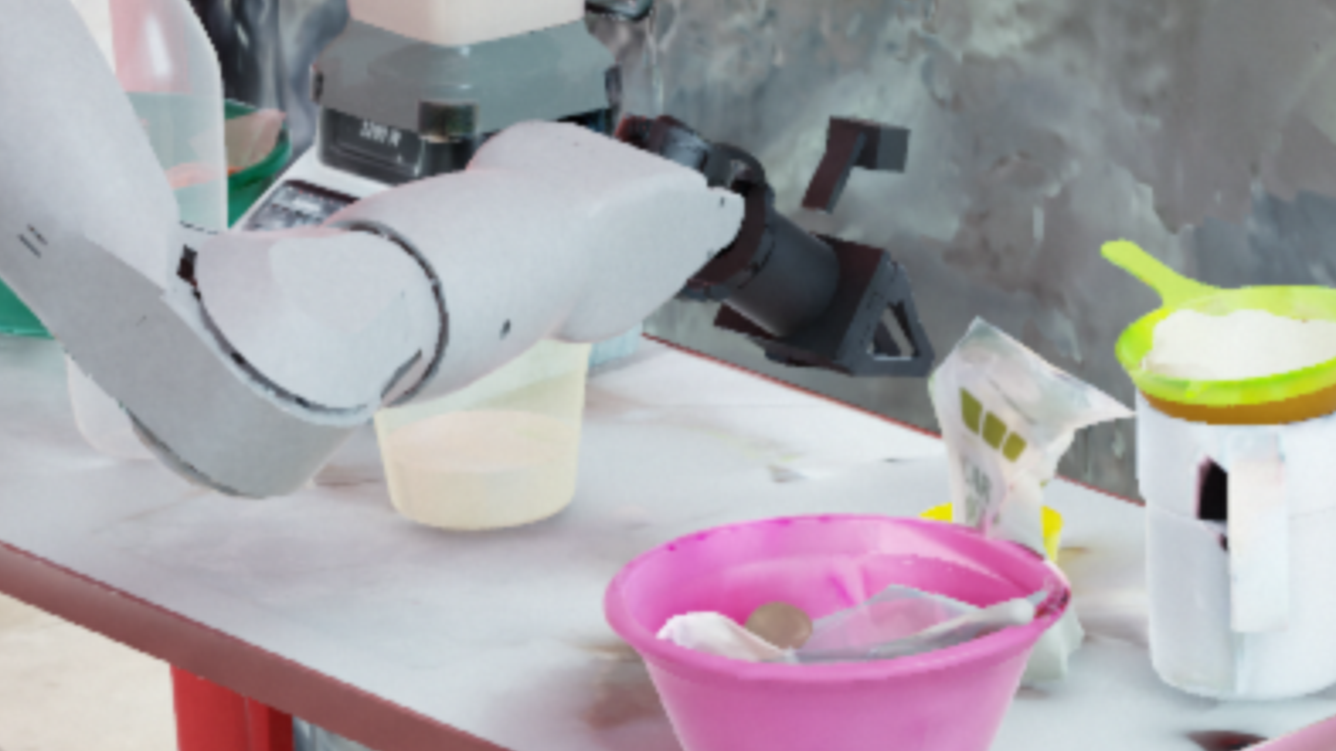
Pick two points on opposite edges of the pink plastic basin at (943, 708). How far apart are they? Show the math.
True span ≈ 19.5 cm
Opposite edges: (646, 662), (1026, 662)
Span in pixels = 1026 − 646 = 380 px
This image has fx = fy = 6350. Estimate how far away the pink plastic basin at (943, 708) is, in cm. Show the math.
Distance = focal length × true span / span in pixels = 6350 × 19.5 / 380 = 325.9 cm
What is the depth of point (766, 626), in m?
3.396
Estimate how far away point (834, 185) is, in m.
3.449
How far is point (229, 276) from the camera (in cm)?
294.6
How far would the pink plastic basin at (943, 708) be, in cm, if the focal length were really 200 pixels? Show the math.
Distance = focal length × true span / span in pixels = 200 × 19.5 / 380 = 10.3 cm
